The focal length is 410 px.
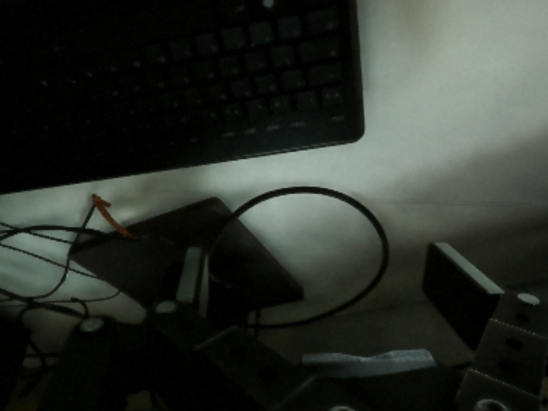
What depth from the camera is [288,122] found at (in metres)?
0.319

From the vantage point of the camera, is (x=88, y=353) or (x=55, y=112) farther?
(x=55, y=112)

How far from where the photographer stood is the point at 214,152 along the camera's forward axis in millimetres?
343

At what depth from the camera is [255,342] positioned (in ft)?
0.296

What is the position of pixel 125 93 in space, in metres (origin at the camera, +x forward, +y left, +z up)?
(0.302, 0.115, 0.086)

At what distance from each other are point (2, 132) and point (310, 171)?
27.8 centimetres

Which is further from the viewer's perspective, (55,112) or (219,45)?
(55,112)

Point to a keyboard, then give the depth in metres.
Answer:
(265, 7), 0.254 metres

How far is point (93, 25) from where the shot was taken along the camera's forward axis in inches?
10.34

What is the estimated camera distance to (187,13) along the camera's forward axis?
0.843ft

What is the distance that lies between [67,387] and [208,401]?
0.030 m

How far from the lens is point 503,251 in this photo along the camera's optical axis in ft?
1.669

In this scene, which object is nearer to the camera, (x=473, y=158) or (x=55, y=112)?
(x=55, y=112)

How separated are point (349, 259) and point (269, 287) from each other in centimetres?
11.5

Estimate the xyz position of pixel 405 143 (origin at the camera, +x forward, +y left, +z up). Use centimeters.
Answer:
(37.4, -11.8, 5.6)

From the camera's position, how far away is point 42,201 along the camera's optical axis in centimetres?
44.9

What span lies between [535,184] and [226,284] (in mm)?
331

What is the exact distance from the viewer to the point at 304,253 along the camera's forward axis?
1.719 ft
